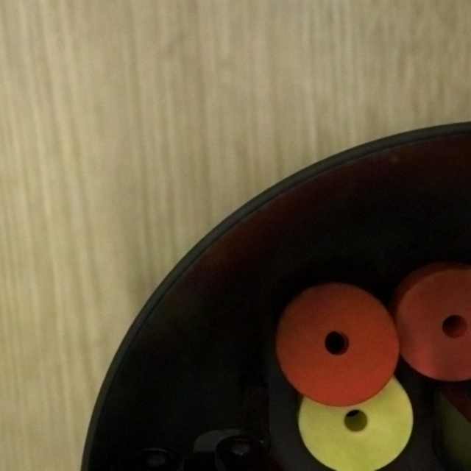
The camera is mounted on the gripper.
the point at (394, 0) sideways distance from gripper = 13 millimeters right
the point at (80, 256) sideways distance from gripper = 88 millimeters left
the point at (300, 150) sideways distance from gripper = 15 millimeters left
